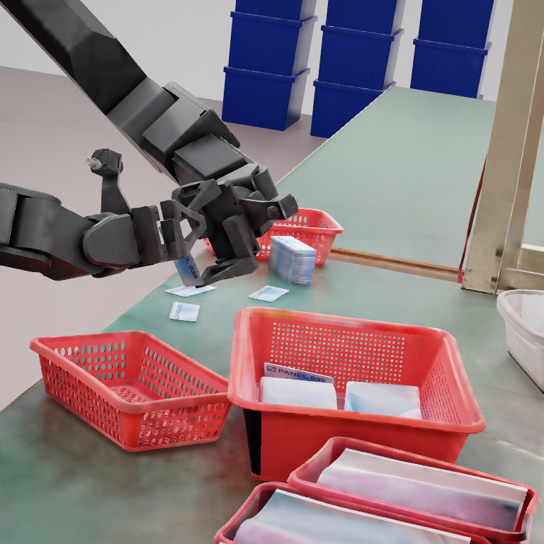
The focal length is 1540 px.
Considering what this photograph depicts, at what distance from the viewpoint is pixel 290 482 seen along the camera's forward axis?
53.48 inches

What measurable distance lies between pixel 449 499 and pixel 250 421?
0.23 meters

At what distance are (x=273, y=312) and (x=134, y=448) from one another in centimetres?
31.8

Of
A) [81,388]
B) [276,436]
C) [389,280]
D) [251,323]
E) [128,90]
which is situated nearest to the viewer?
[276,436]

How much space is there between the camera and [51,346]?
1693 millimetres

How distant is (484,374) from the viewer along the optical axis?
1988mm

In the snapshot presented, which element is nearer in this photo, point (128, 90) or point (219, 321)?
point (219, 321)

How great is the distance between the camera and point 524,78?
232.2cm

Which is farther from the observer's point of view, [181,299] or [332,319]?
[181,299]

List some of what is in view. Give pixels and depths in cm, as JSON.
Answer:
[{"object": "large red basket", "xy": [282, 425], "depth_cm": 150.0}, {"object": "panel", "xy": [183, 308], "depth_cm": 209.2}]

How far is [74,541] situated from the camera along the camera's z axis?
1.34 metres

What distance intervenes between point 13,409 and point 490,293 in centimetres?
98.8

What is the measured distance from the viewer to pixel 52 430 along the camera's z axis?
1.59 metres

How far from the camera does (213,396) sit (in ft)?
5.16

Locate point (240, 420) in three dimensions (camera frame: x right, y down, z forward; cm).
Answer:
(-3.5, 16.4, 169.9)

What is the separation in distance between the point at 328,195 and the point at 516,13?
802 mm

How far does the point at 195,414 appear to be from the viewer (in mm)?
1579

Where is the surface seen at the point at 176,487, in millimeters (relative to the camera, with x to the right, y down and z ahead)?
(-92, 209, 1491)
